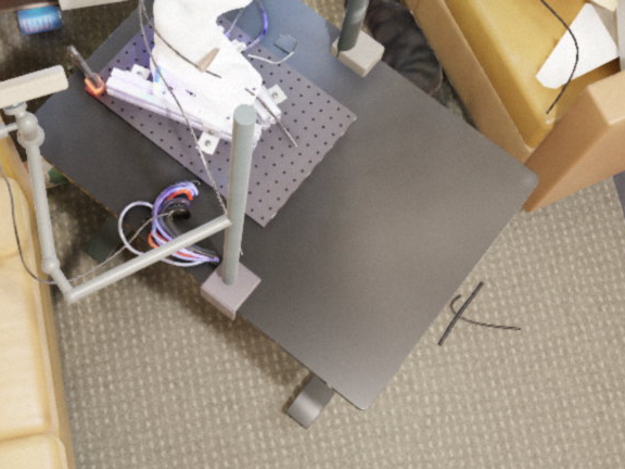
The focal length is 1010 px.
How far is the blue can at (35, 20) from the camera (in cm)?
275.5
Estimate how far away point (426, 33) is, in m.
2.813
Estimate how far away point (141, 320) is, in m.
2.643
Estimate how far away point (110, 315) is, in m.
2.641
